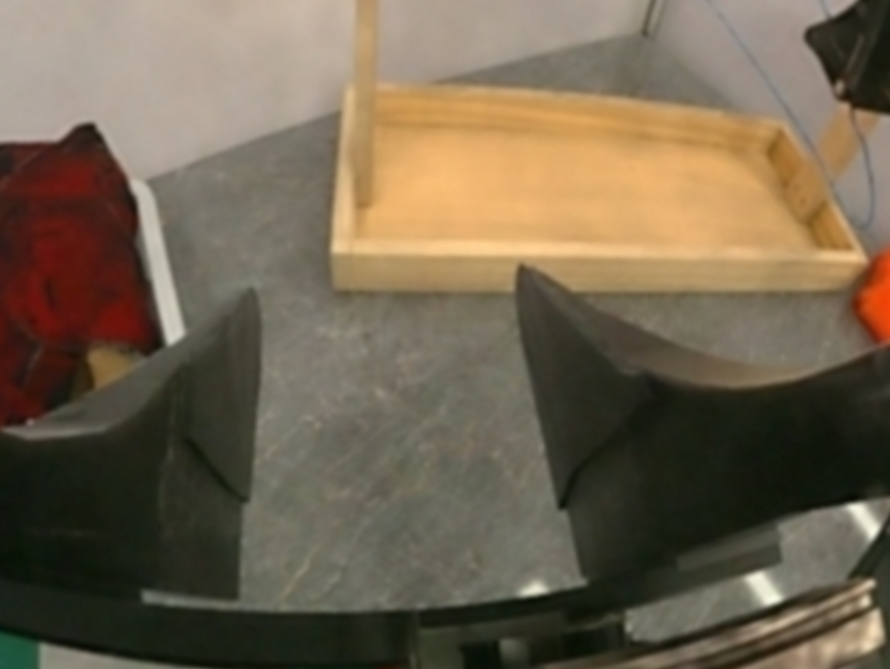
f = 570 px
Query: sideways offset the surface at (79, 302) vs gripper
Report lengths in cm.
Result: Left 17.8 centimeters
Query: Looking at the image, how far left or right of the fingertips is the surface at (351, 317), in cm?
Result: Left 2.7 centimeters
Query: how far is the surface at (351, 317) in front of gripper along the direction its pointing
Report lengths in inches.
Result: Around 6.3 inches
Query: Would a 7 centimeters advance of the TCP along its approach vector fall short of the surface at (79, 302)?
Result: Yes
